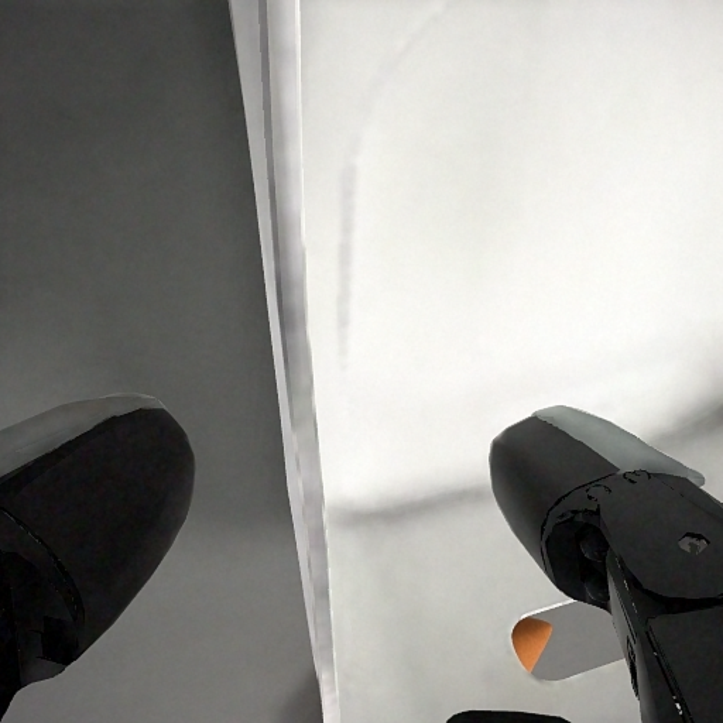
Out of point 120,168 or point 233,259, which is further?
point 233,259

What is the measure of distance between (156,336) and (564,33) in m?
0.12

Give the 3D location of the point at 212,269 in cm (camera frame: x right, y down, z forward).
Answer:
(-3.6, -2.3, 19.9)

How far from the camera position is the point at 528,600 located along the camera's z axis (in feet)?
0.87

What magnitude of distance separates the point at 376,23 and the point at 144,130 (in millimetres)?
53

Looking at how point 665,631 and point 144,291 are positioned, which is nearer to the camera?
point 665,631

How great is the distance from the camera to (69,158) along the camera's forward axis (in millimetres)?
170

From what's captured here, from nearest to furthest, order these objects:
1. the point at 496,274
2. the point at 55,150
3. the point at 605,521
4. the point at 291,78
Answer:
the point at 291,78, the point at 605,521, the point at 55,150, the point at 496,274

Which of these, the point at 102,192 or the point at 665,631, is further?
the point at 102,192

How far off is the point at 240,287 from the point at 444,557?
0.12 m

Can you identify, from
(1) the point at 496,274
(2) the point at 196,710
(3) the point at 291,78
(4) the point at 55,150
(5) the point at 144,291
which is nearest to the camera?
(3) the point at 291,78

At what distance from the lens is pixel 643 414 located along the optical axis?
296mm

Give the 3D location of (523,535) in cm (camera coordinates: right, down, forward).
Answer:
(2.3, 2.5, 11.5)

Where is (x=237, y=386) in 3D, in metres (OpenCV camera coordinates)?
(-0.035, 0.007, 0.228)

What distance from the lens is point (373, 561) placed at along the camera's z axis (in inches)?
10.61

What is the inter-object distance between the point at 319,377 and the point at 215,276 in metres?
0.05

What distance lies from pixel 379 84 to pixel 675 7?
0.238 ft

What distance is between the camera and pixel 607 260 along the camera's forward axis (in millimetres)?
237

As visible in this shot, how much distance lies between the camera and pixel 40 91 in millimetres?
159

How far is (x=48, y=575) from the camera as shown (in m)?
0.10

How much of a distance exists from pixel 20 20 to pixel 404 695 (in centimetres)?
19.8

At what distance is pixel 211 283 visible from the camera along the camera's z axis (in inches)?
7.95

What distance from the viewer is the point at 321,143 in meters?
0.18
